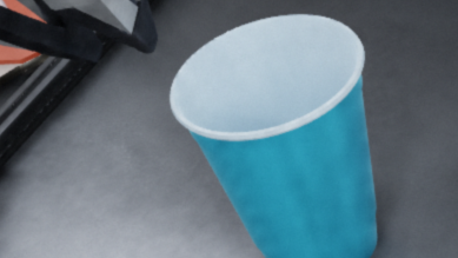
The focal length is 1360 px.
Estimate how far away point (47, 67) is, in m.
0.903
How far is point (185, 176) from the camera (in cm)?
79.2
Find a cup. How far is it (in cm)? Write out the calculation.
Pixel: (296, 90)
Edges: (206, 157), (368, 144)
Span in pixels = sqrt((368 - 206)**2 + (157 - 144)**2) = 163 px
True span ~ 7.8 cm
Depth = focal length * true span / span in pixels = 1360 * 7.8 / 163 = 65.1 cm
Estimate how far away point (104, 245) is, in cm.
76.3
